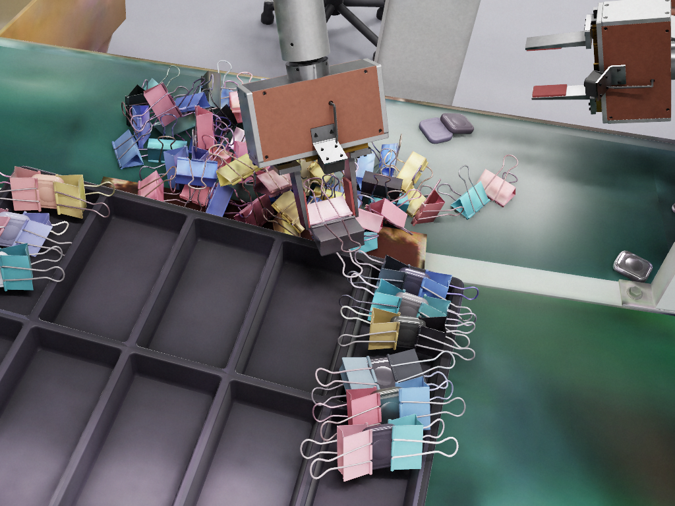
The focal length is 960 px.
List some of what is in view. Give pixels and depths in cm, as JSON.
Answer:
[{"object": "pink clip", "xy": [156, 184], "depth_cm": 124.3}, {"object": "teal clip", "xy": [156, 155], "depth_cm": 131.0}]

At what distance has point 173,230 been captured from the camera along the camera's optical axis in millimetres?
1202

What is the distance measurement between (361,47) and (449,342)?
188.0cm

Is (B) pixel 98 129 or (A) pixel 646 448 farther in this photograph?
(B) pixel 98 129

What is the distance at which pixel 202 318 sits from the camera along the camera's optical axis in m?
1.12

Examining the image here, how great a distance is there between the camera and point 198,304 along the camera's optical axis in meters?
1.13

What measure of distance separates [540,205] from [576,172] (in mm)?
102

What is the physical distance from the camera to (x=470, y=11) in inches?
59.45

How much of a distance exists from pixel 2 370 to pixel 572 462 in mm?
633

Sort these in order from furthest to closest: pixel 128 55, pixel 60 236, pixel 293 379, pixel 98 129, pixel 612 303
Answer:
pixel 128 55
pixel 98 129
pixel 612 303
pixel 60 236
pixel 293 379

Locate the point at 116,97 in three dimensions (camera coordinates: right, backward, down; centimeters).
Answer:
(-32.4, -140.6, -22.9)

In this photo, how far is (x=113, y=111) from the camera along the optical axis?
1384 mm

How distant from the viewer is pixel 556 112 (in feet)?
9.00

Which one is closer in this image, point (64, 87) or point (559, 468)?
point (559, 468)

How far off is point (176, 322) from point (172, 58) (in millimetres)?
1723

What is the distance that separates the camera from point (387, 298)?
1.09 meters

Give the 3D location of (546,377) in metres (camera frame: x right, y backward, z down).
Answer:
(0.253, -1.164, 0.151)

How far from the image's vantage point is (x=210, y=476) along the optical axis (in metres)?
0.98
